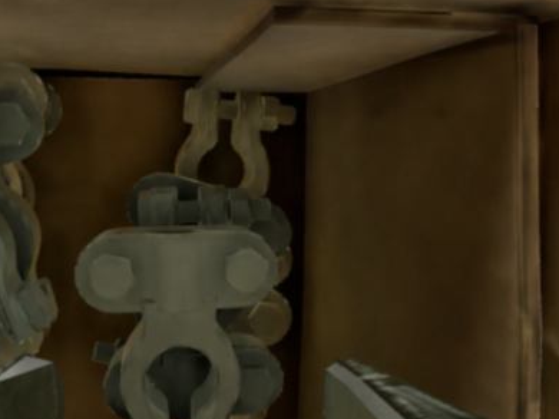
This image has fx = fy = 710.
(1) Operator check: the point at (52, 172) left or right of TCP?
Solution: left
(2) Give me the side offset to the point at (397, 56), measured from the fingertips.
Solution: right by 3.8 centimetres
(3) Estimate how far from the lens the point at (397, 56) is.
Solution: 13.2 centimetres
